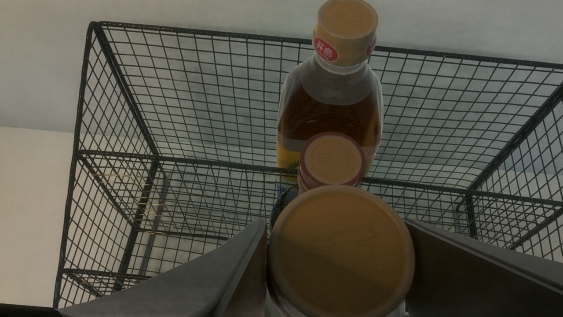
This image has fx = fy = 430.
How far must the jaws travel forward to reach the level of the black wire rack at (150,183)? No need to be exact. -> 25 centimeters
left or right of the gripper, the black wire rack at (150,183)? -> Left
